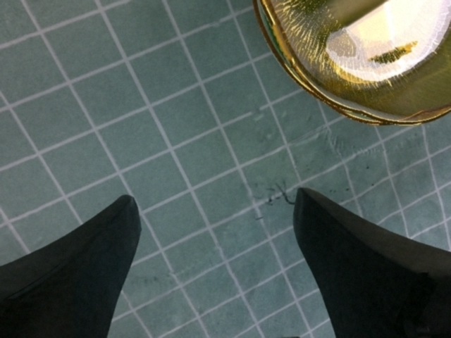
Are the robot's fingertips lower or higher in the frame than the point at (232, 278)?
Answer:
The robot's fingertips are higher in the frame.
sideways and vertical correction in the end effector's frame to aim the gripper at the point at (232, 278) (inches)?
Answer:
To line the gripper up with the point at (232, 278) in its own frame, it should move 0.5 inches to the right and 5.0 inches down.
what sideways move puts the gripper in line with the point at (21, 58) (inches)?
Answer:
Laterally, the point at (21, 58) lies away from the gripper tips by 5.7 inches to the left.
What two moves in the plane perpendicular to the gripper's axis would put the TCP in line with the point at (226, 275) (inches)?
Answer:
To center the point at (226, 275) on the tool axis, the gripper moves 0.3 inches to the right and 4.9 inches down.
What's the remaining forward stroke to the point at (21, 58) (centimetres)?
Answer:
Looking down the gripper's axis, the fingertips are behind the point at (21, 58) by 10.4 centimetres.
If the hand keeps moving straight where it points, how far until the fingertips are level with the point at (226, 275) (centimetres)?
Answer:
For the fingertips to be even with the point at (226, 275), the arm must advance 6.8 centimetres.
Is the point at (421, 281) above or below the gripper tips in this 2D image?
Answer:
The point at (421, 281) appears below the gripper tips in the 2D image.
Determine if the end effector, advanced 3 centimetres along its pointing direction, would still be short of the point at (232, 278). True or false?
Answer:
true
